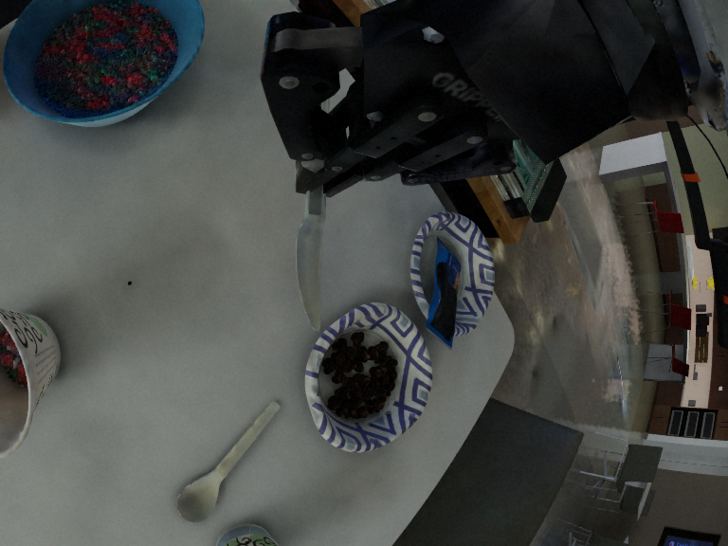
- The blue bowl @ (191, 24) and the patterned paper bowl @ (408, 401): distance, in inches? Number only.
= 16.9
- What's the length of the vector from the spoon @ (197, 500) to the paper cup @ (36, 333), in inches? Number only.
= 7.9
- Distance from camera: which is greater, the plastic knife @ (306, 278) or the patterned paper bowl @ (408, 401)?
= patterned paper bowl
